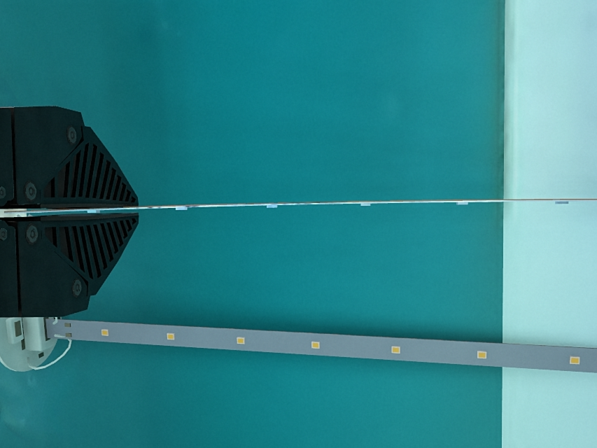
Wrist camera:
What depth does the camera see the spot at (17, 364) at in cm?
~24.9 cm
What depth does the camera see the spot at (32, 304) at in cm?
~13.5 cm
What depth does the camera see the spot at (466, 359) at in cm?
~20.5 cm
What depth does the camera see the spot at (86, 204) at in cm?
~16.3 cm
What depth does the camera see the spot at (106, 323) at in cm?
~24.6 cm
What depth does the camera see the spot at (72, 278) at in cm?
~15.5 cm
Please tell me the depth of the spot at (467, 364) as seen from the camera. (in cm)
~20.6 cm
